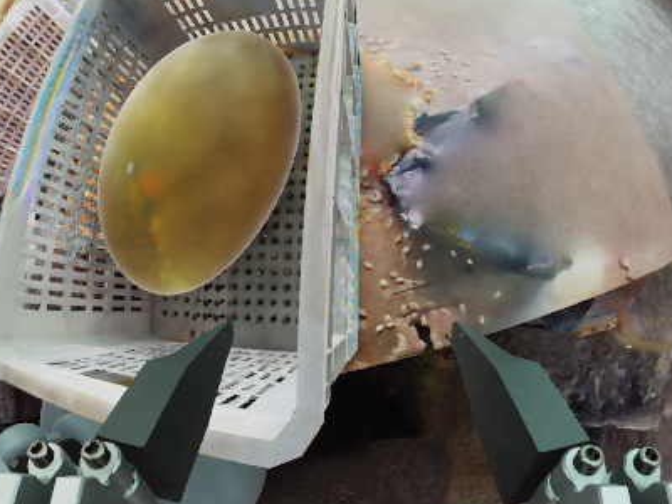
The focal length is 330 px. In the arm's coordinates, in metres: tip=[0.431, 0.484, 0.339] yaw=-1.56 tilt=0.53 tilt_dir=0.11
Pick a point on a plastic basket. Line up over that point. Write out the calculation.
Plastic basket: at (313, 333)
Spot straight below the gripper: (362, 319)
Offset right in the picture ~ -0.017 m
Offset up in the picture ~ -0.005 m
Picture right, in the arm's axes = (cos(yaw), sin(yaw)) = (cos(-1.56), sin(-1.56)) = (0.011, -1.000)
Picture up, in the arm's axes = (-sin(yaw), cos(yaw)) = (1.000, 0.011)
Move = offset right * picture right + offset up * picture up = -0.017 * (0.011, -1.000) + (-0.005) * (1.000, 0.011) = (-0.005, 0.017) m
Target = tip + move = (0.431, 0.484) + (-0.005, 0.017) = (0.426, 0.501) m
Length of the move = sqrt((-0.005)**2 + 0.017**2) = 0.018 m
Lined up already (within 0.02 m)? 0.018 < 0.02, so yes
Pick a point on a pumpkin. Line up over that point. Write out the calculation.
Pumpkin: at (220, 155)
Spot straight below the gripper: (362, 319)
Offset right in the picture ~ -0.121 m
Offset up in the picture ~ 0.143 m
Picture right, in the arm's axes = (cos(yaw), sin(yaw)) = (cos(-1.56), sin(-1.56)) = (0.011, -1.000)
Picture up, in the arm's axes = (-sin(yaw), cos(yaw)) = (1.000, 0.011)
Move = offset right * picture right + offset up * picture up = -0.121 * (0.011, -1.000) + 0.143 * (1.000, 0.011) = (0.142, 0.123) m
Target = tip + move = (0.431, 0.484) + (0.142, 0.123) = (0.573, 0.607) m
Length of the move = sqrt(0.142**2 + 0.123**2) = 0.188 m
Lined up already (within 0.02 m)? 0.188 >= 0.02, so no
